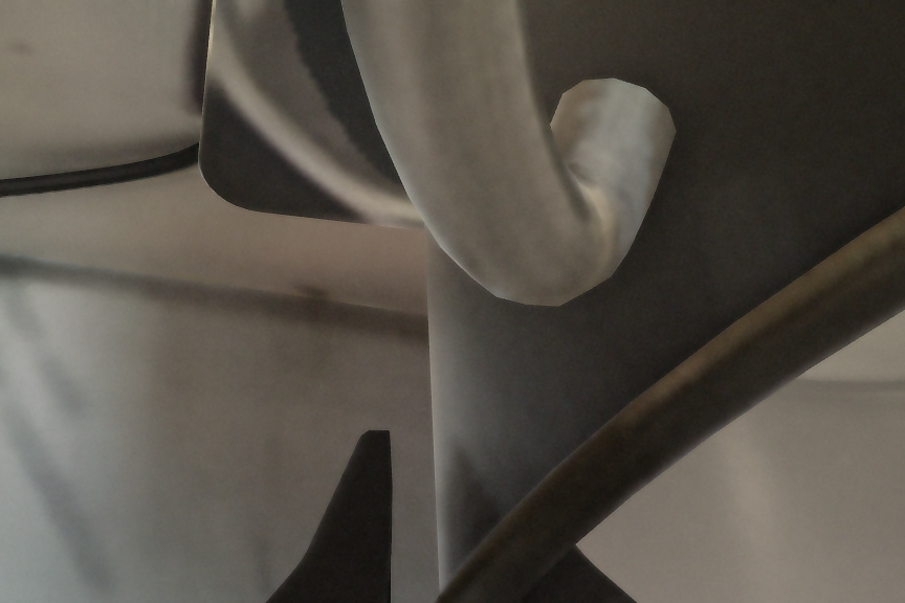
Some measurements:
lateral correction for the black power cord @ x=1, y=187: Left
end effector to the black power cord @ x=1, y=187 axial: 27.2 cm
